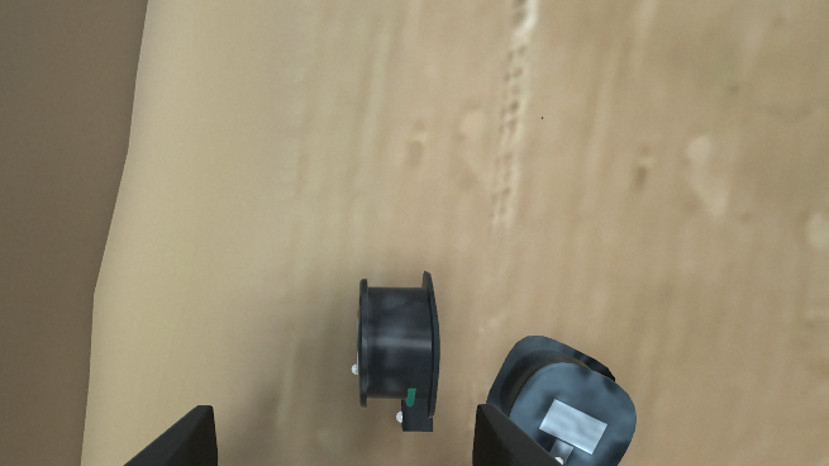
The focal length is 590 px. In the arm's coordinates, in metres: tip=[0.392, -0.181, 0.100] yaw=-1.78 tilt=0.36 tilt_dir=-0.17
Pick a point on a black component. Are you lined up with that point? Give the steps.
Black component: at (405, 358)
Where the gripper would land: (352, 333)
Error right in the picture ≈ 0.014 m
Error up in the picture ≈ 0.001 m
Picture right, in the arm's axes = (cos(yaw), sin(yaw)) = (cos(-1.78), sin(-1.78)) = (-0.208, -0.978)
Picture up, in the arm's axes = (-sin(yaw), cos(yaw)) = (0.978, -0.208)
Move = error right × picture right + error up × picture up = 0.014 × (-0.208, -0.978) + 0.001 × (0.978, -0.208) = (-0.002, -0.014) m
Goal = tip + move = (0.392, -0.181) + (-0.002, -0.014) = (0.390, -0.195) m
Length of the move = √((-0.002)² + (-0.014)²) = 0.014 m
Lined up (within 0.02 m)? 0.014 < 0.02, so yes
